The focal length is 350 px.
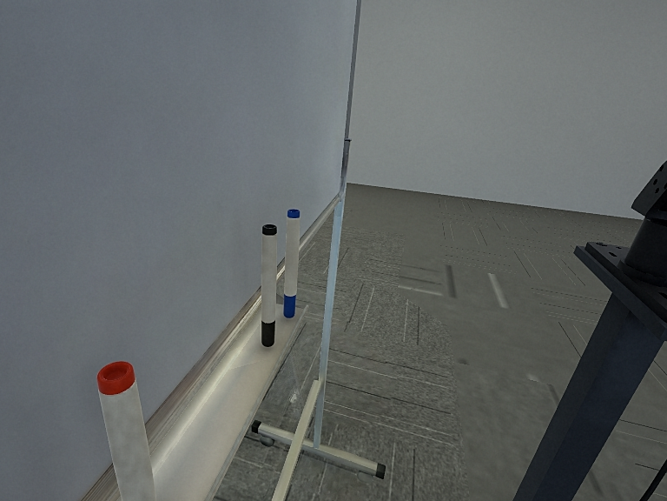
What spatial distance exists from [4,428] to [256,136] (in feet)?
0.71

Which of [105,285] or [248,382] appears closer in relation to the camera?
[105,285]

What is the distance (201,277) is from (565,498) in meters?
0.60

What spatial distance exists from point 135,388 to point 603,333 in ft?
1.67

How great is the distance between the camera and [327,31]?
424mm

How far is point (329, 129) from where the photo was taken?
1.699 feet

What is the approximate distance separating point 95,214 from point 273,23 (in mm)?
211

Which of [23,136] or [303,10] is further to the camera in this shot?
[303,10]

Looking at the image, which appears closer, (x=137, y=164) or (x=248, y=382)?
(x=137, y=164)

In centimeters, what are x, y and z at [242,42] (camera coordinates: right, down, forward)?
(-5.9, -13.1, 21.8)

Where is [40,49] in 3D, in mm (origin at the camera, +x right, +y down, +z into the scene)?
(-87, -59, 97)

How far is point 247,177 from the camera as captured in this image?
25.5cm

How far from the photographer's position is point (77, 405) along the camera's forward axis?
129 millimetres

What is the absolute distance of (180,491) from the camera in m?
0.17

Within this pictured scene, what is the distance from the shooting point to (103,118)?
12.3 cm

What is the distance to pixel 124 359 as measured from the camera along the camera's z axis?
0.15m

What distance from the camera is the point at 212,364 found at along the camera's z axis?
231 millimetres
